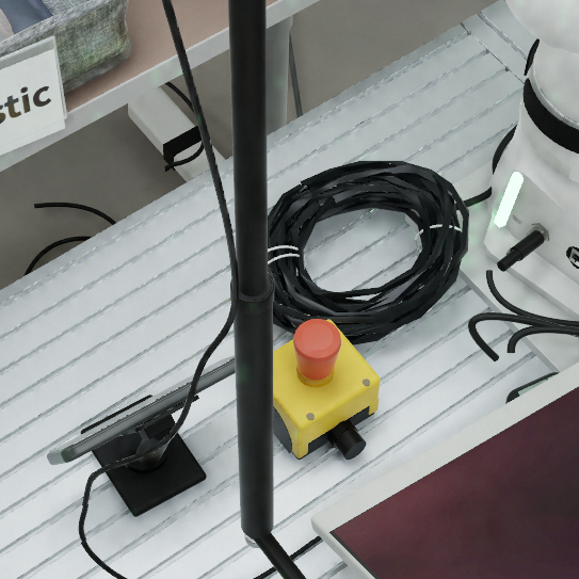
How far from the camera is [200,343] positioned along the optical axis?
1.387 m

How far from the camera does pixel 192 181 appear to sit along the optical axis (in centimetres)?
147.4

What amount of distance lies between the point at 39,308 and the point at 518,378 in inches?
14.78

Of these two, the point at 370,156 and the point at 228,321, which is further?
the point at 370,156

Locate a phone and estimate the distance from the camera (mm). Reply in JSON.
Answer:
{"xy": [85, 438], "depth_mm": 1206}

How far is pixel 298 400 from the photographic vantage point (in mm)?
1299

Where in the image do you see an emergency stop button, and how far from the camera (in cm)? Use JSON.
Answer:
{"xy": [314, 360], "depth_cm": 126.9}

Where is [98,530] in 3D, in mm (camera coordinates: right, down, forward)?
(-138, 175, 1302)

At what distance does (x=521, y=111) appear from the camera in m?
1.356

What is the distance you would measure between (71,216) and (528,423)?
1165mm

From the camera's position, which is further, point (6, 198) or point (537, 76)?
point (6, 198)

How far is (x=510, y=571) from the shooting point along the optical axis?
1.169m

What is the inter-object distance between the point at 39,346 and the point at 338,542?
0.307 m

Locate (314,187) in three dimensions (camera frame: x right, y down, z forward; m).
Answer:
(0.020, -0.082, 1.435)

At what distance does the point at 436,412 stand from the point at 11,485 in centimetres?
32.2

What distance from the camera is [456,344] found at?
54.80 inches

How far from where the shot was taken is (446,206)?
140.6 cm

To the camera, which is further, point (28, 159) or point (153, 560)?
point (28, 159)

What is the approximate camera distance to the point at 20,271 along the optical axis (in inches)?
89.95
